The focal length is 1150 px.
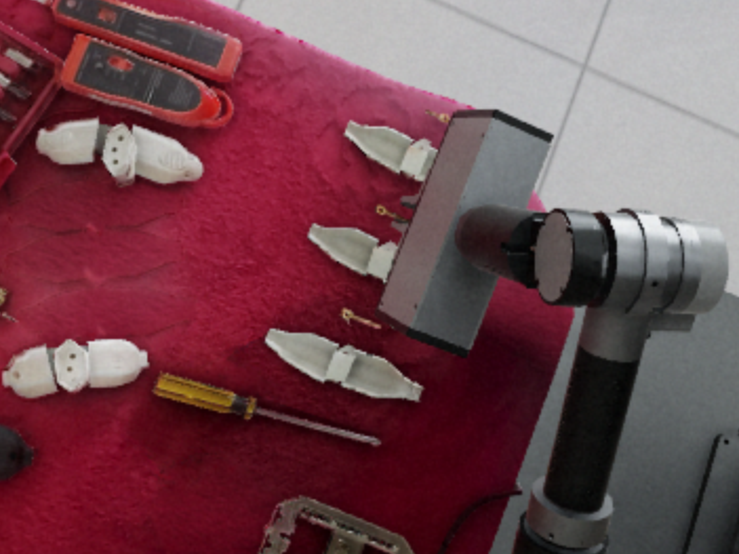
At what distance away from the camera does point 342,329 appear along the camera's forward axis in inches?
35.90

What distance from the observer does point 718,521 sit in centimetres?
134.9

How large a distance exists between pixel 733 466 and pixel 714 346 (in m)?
0.144

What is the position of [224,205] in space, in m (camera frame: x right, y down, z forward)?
(-0.115, -0.057, 0.912)

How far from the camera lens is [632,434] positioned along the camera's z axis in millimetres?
1364

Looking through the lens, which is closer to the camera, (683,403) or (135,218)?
(135,218)

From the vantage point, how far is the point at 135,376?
0.881 meters

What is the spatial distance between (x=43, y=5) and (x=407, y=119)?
0.998 feet

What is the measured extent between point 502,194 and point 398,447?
267 mm

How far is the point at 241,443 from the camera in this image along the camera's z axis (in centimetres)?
88.9

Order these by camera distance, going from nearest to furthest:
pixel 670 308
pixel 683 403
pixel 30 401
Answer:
pixel 670 308 → pixel 30 401 → pixel 683 403

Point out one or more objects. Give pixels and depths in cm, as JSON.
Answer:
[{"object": "white plug housing", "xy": [361, 376], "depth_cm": 90.5}, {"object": "orange cable tester", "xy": [188, 108], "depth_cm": 89.1}]

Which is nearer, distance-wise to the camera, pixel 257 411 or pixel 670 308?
pixel 670 308

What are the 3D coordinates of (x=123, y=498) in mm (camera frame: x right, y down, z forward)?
(-183, 164, 871)

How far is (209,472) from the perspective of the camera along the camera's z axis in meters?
0.882

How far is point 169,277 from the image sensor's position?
899 millimetres

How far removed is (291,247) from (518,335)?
7.75 inches

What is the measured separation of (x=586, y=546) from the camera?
2.122ft
